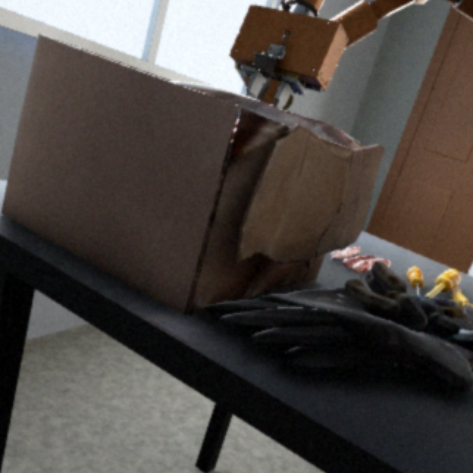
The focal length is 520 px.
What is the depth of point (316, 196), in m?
0.472
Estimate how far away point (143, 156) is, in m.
0.422
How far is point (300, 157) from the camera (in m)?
0.432
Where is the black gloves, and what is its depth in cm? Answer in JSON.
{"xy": [328, 318], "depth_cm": 43.9}
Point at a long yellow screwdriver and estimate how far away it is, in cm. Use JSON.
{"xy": [453, 275], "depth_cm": 85.0}
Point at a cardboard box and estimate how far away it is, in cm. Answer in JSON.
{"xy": [94, 147], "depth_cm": 44.2}
